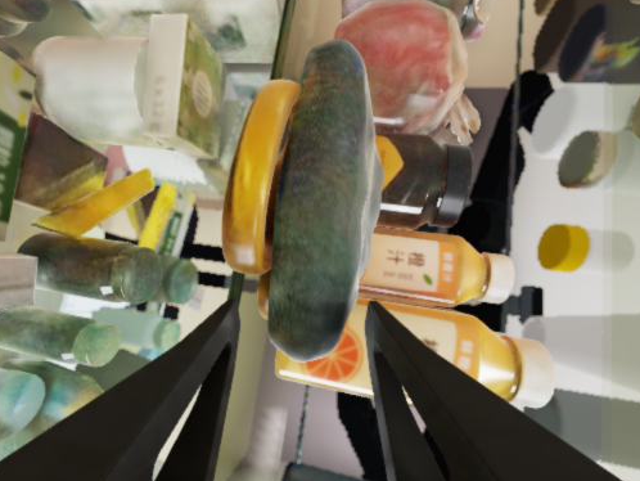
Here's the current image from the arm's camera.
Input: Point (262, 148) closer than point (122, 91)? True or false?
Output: true
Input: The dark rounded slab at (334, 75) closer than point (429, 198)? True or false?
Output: true
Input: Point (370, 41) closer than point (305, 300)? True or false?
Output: false
